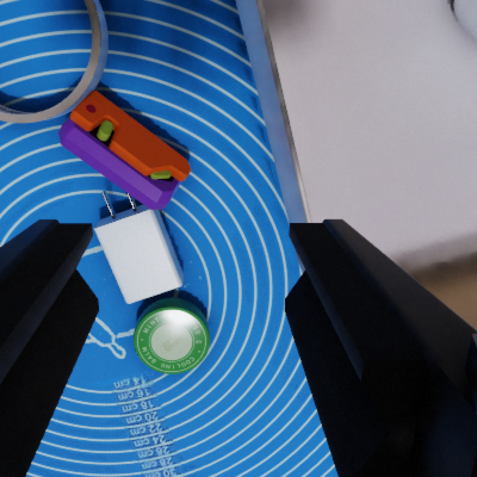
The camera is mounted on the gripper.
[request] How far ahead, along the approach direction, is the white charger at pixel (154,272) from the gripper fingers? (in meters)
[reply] 0.146 m
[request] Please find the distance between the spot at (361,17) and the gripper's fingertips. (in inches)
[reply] 8.1 in
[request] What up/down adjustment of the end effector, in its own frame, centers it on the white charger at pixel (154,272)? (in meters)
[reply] down: 0.065 m
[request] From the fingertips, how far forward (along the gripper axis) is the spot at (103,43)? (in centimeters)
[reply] 15.6 cm
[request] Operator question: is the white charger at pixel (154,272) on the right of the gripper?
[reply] nope
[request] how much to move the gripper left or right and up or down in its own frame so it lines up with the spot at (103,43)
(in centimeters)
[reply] left: 4.8 cm, up: 5.5 cm
